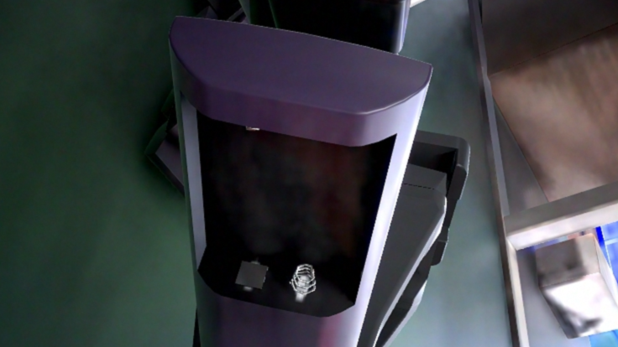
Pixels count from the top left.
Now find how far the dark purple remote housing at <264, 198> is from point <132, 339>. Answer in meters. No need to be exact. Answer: about 0.28 m
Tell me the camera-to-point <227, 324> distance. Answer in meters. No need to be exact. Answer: about 0.16 m
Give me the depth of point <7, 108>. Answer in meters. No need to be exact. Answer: about 0.37 m
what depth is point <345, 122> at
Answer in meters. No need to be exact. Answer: about 0.11 m
